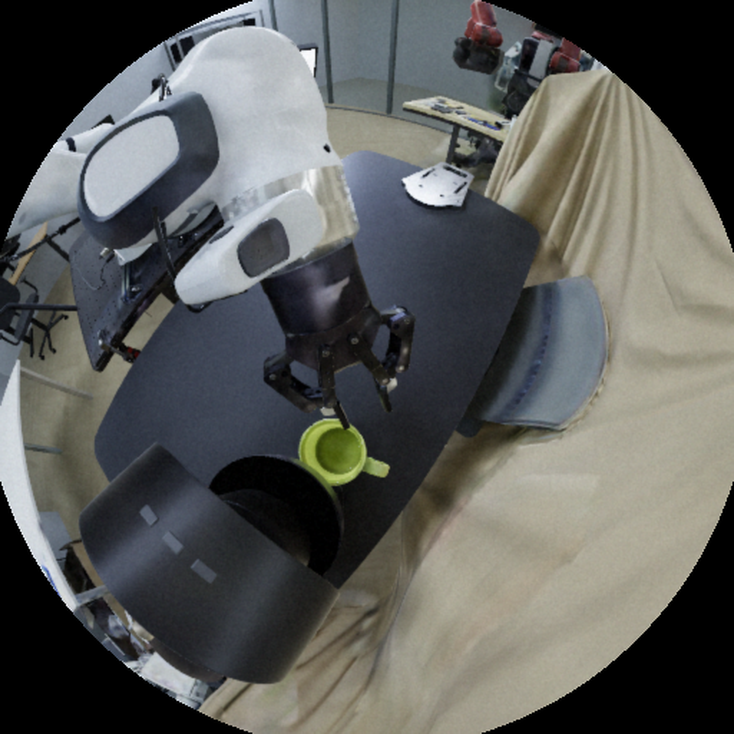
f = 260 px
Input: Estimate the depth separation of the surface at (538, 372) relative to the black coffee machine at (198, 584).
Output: About 51.1 cm.
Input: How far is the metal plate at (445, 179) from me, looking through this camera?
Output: About 64.9 cm.
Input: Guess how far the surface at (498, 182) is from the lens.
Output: About 61.4 cm.
